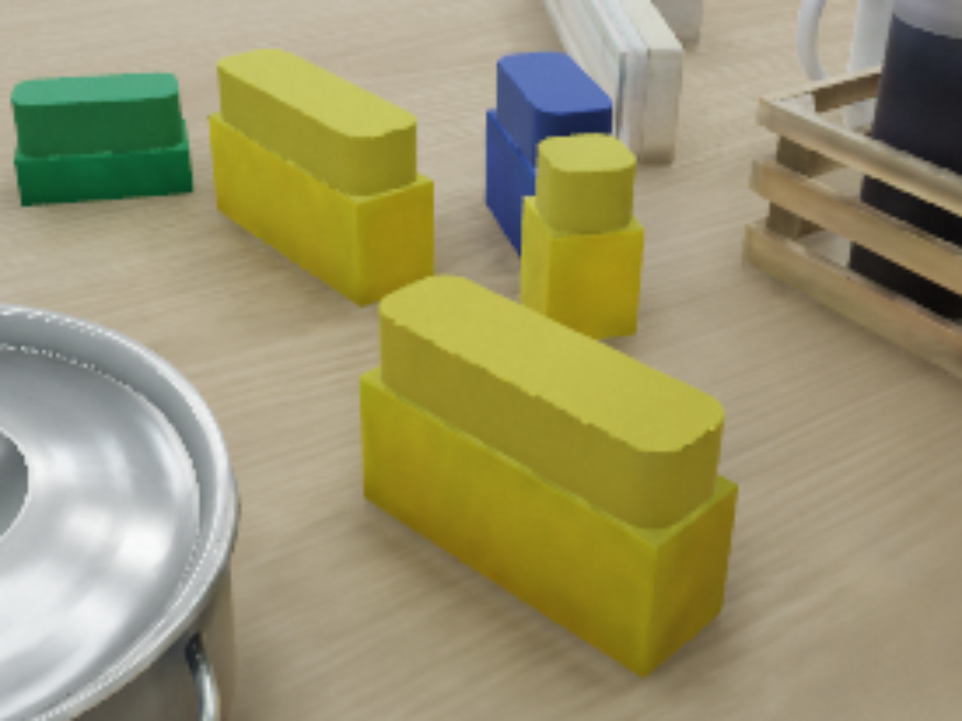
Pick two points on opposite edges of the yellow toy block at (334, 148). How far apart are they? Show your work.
Physical size ≈ 6.4 cm
Endpoints: (283, 251), (363, 91)
Size in pixels = √((363 - 283)² + (251 - 91)²) = 179 px
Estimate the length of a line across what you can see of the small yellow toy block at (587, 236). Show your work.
Physical size ≈ 4.1 cm
Endpoints: (521, 236), (643, 236)
Size in pixels = 643 - 521 = 122 px
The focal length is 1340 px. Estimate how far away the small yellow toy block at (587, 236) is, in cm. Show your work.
Depth = focal length · physical size / size in pixels = 1340 · 4.1 / 122 = 45.0 cm
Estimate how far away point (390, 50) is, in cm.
66.4
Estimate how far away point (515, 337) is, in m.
0.317
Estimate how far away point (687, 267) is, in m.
0.476
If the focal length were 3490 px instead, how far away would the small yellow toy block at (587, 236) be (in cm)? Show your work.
Depth = focal length · physical size / size in pixels = 3490 · 4.1 / 122 = 117.3 cm
